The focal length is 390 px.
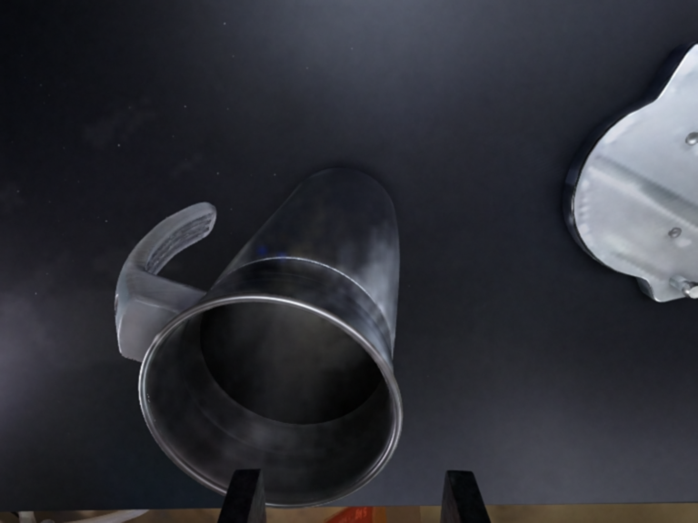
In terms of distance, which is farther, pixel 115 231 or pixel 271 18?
pixel 115 231

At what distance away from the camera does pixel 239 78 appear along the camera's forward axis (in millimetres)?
303

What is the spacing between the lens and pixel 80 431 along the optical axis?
0.453 m

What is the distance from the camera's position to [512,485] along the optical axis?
429mm

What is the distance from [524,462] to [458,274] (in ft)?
0.762

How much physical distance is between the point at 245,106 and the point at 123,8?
4.36 inches

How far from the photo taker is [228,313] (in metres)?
0.197

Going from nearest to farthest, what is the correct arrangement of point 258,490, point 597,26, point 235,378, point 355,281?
point 258,490
point 355,281
point 235,378
point 597,26

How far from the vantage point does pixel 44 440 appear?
463 mm

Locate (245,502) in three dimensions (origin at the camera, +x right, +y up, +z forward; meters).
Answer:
(-0.025, -0.058, 0.093)

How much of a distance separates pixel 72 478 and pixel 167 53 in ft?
1.663

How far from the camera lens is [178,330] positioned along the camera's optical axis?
0.426 feet

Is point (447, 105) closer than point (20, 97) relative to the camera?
Yes

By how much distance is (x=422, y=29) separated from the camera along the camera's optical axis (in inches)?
11.08

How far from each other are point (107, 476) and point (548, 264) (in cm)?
55.1

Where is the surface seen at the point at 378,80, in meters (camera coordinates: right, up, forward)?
(0.022, 0.137, 0.296)

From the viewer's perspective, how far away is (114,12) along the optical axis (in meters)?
0.294
